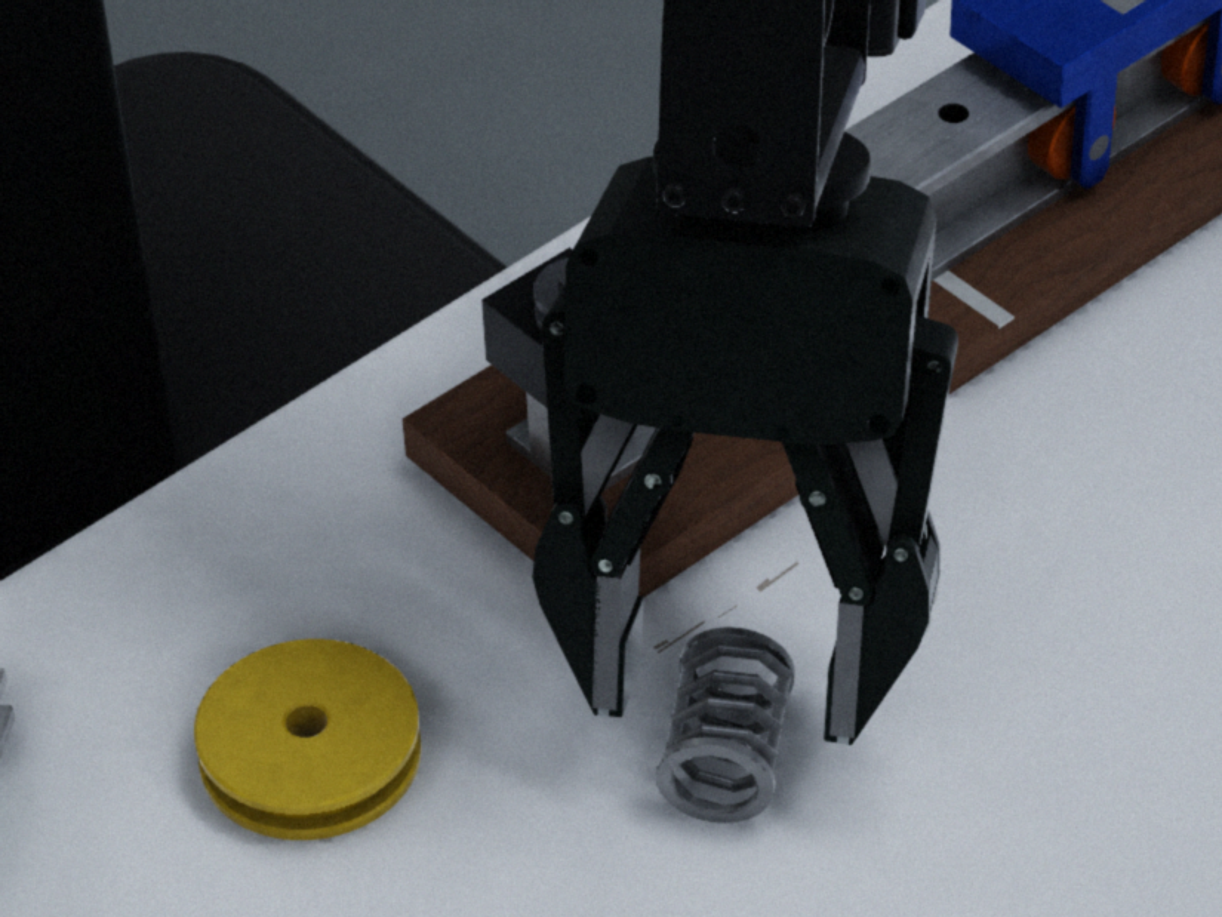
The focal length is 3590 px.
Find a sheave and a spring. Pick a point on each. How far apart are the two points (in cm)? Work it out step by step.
Sheave: pixel (329, 747), depth ≈ 89.2 cm
Spring: pixel (695, 744), depth ≈ 87.4 cm
Difference across the image ≈ 9.1 cm
Depth difference = 89.2 - 87.4 = 1.8 cm
Straight-line distance = √(difference across the image² + depth difference²) = √(9.1² + 1.8²) = 9.3 cm
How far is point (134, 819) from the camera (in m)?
0.894
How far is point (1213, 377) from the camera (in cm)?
100.8
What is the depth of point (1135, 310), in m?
1.027
